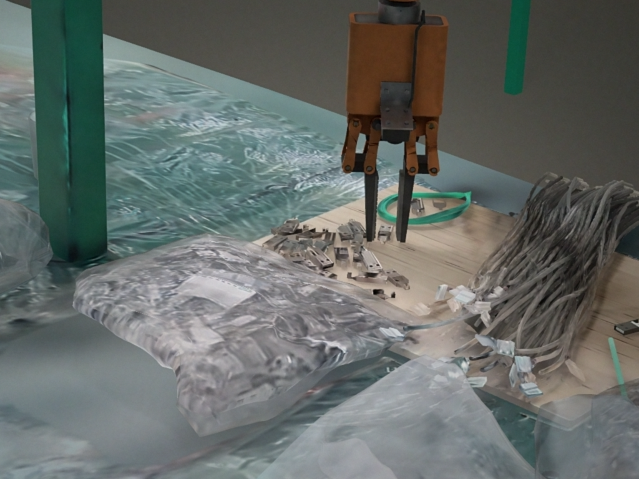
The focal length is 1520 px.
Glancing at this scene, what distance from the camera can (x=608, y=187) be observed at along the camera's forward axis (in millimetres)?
1463

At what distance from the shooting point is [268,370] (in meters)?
1.10

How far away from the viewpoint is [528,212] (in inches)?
57.11

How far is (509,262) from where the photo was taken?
1.36 m

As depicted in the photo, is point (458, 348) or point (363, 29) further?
point (363, 29)

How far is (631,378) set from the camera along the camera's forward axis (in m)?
1.18

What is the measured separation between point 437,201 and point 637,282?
0.790 feet

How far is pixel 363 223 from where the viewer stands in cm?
144.2

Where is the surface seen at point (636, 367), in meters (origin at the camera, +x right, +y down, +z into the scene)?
(0.248, 0.100, 1.193)

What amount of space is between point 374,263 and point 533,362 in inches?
9.47

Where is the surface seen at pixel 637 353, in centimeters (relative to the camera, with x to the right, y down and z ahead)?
(25.4, 9.1, 121.5)

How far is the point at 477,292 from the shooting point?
1226mm

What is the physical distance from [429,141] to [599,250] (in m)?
0.18

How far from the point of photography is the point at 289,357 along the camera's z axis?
3.677 feet

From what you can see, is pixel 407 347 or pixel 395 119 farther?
pixel 395 119

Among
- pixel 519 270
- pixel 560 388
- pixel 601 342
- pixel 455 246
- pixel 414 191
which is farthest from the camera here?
pixel 414 191

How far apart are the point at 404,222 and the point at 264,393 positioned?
1.094ft
